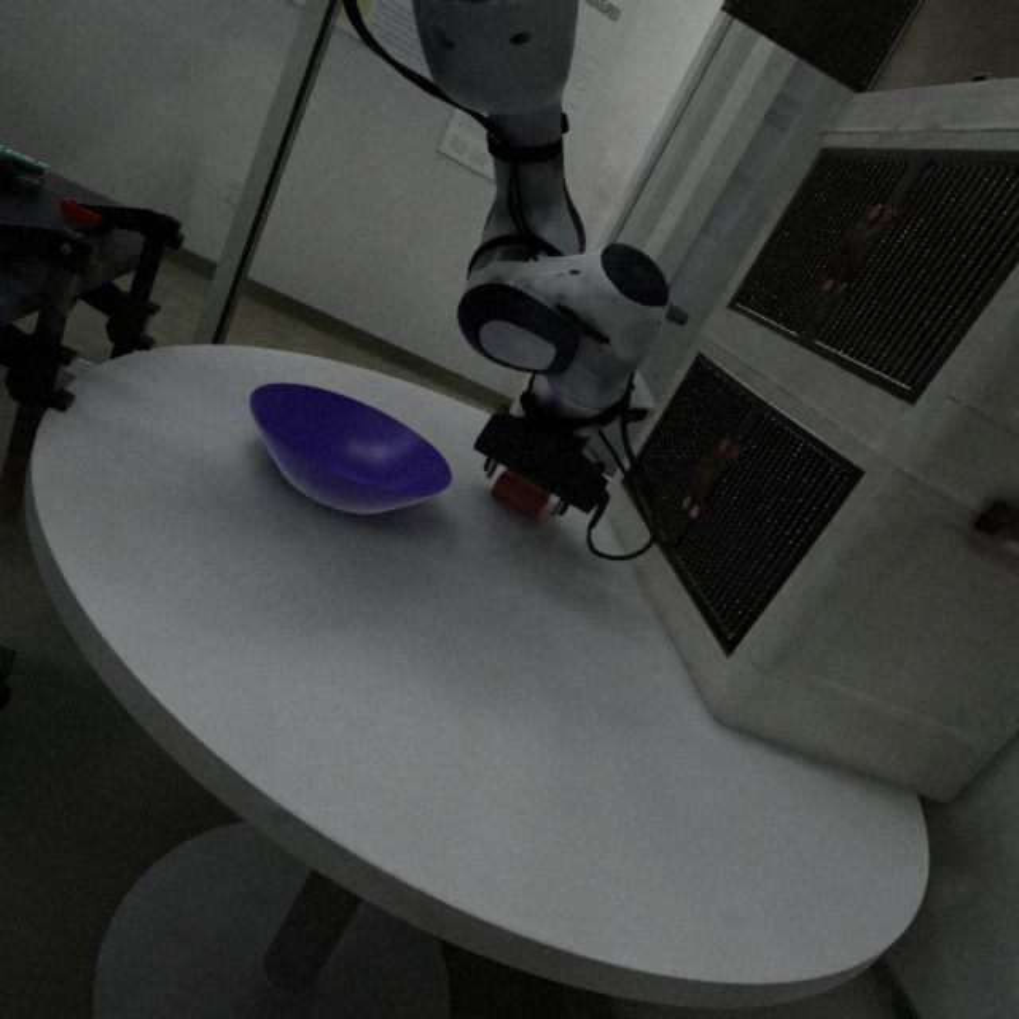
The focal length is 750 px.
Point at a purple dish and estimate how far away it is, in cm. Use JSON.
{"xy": [349, 432], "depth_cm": 78.6}
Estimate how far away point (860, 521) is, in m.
0.601
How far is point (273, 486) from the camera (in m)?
0.663
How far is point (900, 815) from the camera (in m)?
0.682
